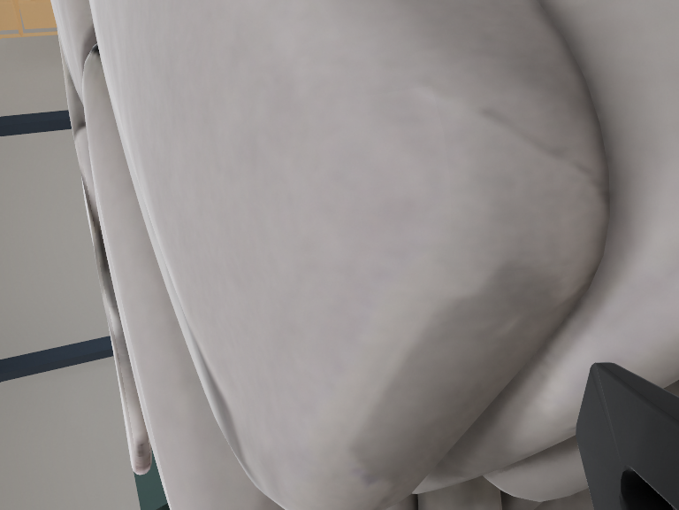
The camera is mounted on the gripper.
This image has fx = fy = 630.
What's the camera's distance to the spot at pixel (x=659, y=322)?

About 13.3 cm.

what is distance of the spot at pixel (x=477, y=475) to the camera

About 24.8 cm.

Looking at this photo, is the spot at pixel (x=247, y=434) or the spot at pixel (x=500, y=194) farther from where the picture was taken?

The spot at pixel (x=247, y=434).

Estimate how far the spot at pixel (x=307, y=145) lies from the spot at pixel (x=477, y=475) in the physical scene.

About 16.7 cm.

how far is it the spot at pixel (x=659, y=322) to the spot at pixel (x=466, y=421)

About 6.7 cm.

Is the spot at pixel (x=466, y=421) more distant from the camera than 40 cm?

Nope.

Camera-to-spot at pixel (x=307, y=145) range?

About 14.0 cm.

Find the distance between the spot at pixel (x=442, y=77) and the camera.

About 11.9 cm.

